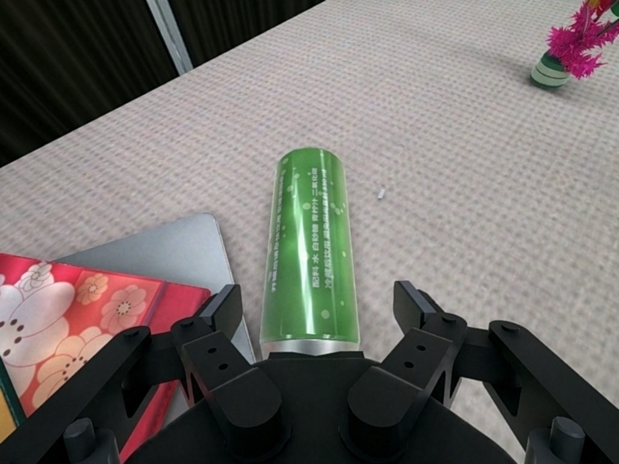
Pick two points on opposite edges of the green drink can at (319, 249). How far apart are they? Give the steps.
Actual span ≈ 5.2 cm
Endpoints: (267, 254), (351, 247)
Span in pixels = √((351 − 267)² + (254 − 247)²) = 84 px
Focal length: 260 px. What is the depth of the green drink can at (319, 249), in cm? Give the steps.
Distance from the camera = focal length × actual span / span in pixels = 260 × 5.2 / 84 = 16.1 cm
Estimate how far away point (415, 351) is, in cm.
7.4
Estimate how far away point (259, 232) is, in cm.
21.9
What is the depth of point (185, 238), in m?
0.20
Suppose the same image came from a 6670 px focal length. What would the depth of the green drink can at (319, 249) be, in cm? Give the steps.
Distance from the camera = focal length × actual span / span in pixels = 6670 × 5.2 / 84 = 412.9 cm
